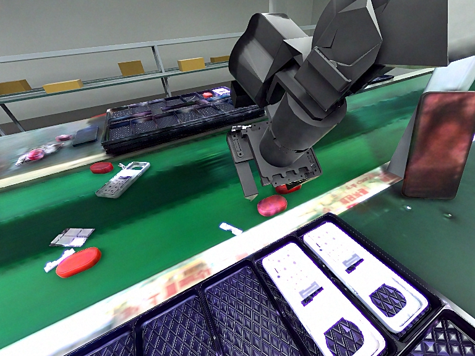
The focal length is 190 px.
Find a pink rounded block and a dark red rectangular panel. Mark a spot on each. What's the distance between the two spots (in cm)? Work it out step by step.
Pink rounded block: pixel (276, 207), depth ≈ 34.5 cm
Dark red rectangular panel: pixel (430, 158), depth ≈ 32.0 cm
Gap across the image ≈ 27.5 cm
Depth gap = 34.5 - 32.0 = 2.5 cm
Straight-line distance = sqrt(gap across the image^2 + depth gap^2) = sqrt(27.5^2 + 2.5^2) = 27.6 cm
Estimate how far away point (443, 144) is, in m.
0.310
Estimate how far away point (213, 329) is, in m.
0.203
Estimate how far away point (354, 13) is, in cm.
9.9
